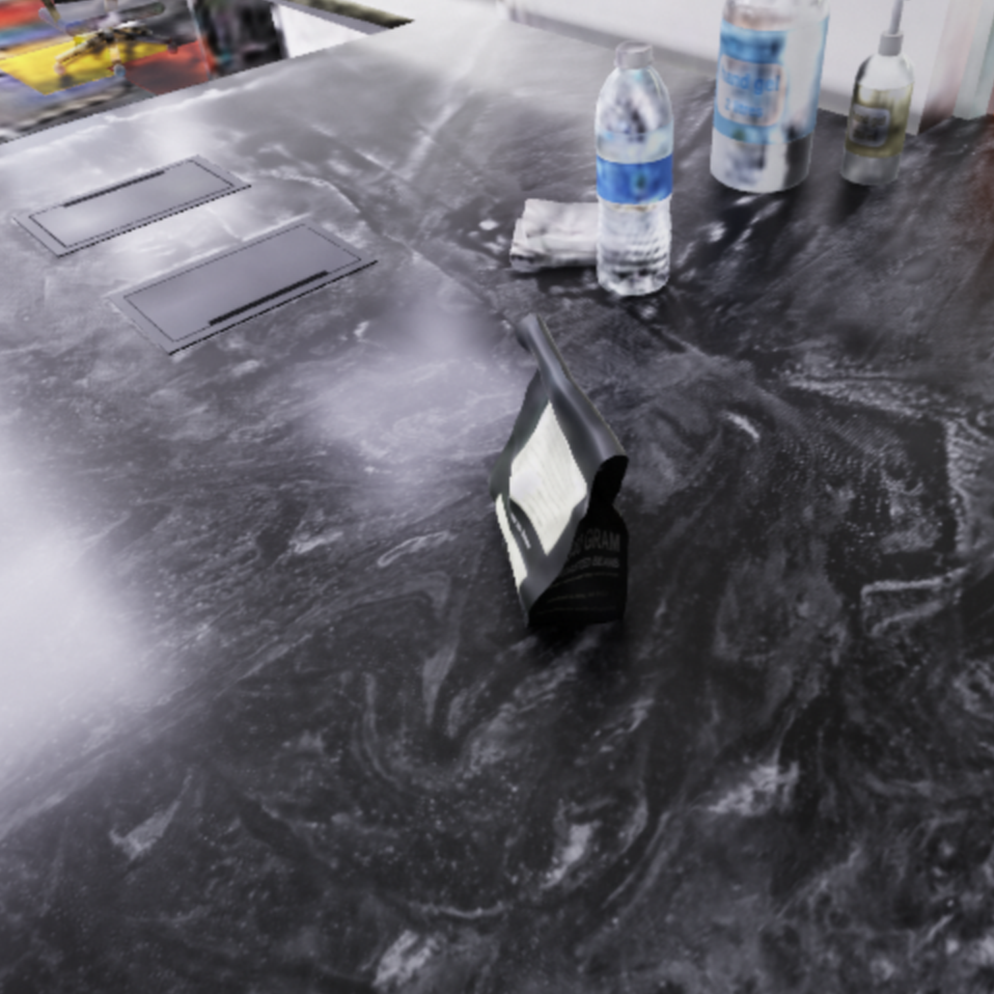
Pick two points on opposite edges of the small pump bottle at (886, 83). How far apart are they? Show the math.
True size ~ 5.4 cm
Opposite edges: (855, 80), (912, 86)
Size in pixels = sqrt((912 - 855)**2 + (86 - 80)**2) = 57 px
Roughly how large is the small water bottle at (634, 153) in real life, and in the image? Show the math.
True size ~ 18.9 cm
Opposite edges: (634, 69), (634, 295)
Size in pixels = 295 - 69 = 226 px
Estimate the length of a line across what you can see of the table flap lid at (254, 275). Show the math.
True size ~ 19.6 cm
Opposite edges: (148, 319), (333, 244)
Size in pixels = sqrt((333 - 148)**2 + (319 - 244)**2) = 200 px
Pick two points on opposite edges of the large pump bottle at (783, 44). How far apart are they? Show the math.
True size ~ 10.1 cm
Opposite edges: (720, 36), (825, 50)
Size in pixels = sqrt((825 - 720)**2 + (50 - 36)**2) = 106 px
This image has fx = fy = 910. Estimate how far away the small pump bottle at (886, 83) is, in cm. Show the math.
Depth = focal length * true size / size in pixels = 910 * 5.4 / 57 = 86.2 cm
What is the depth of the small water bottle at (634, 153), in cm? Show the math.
Depth = focal length * true size / size in pixels = 910 * 18.9 / 226 = 76.1 cm
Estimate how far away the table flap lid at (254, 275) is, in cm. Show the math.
Depth = focal length * true size / size in pixels = 910 * 19.6 / 200 = 89.2 cm
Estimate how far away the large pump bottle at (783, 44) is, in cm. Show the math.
Depth = focal length * true size / size in pixels = 910 * 10.1 / 106 = 86.7 cm
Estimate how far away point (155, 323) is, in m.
0.831
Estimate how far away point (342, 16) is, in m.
1.678
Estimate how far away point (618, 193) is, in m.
0.756
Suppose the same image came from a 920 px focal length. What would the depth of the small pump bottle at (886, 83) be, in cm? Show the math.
Depth = focal length * true size / size in pixels = 920 * 5.4 / 57 = 87.2 cm
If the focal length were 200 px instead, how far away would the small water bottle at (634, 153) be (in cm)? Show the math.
Depth = focal length * true size / size in pixels = 200 * 18.9 / 226 = 16.7 cm
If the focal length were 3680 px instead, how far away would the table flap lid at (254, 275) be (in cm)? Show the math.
Depth = focal length * true size / size in pixels = 3680 * 19.6 / 200 = 360.6 cm
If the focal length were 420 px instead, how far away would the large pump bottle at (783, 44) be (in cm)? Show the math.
Depth = focal length * true size / size in pixels = 420 * 10.1 / 106 = 40.0 cm
